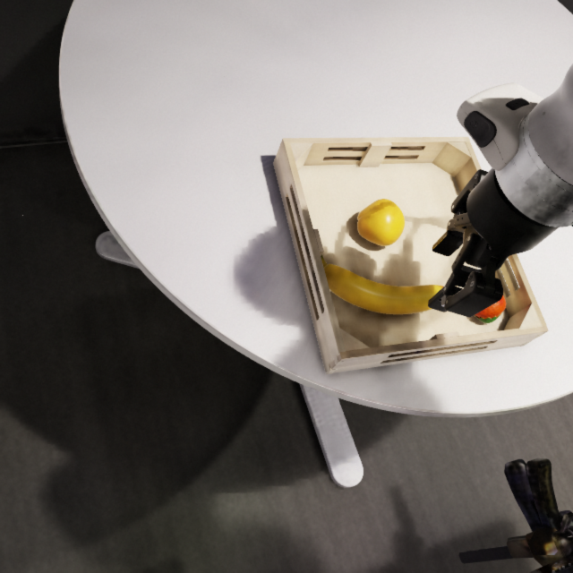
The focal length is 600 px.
How far away from the viewer does the yellow round fruit seen at [385, 217] sit?
The depth is 74.0cm.

Please tell me the depth of point [255, 224] as seen from the camera.
Maybe 75.7cm.

Point [288, 549] — depth?
Maybe 130.4cm.

Need to know the nearer one: point [429, 320] or point [489, 240].
Point [489, 240], by the look of it.

please estimate depth for point [14, 418]
About 128.2cm from the camera.

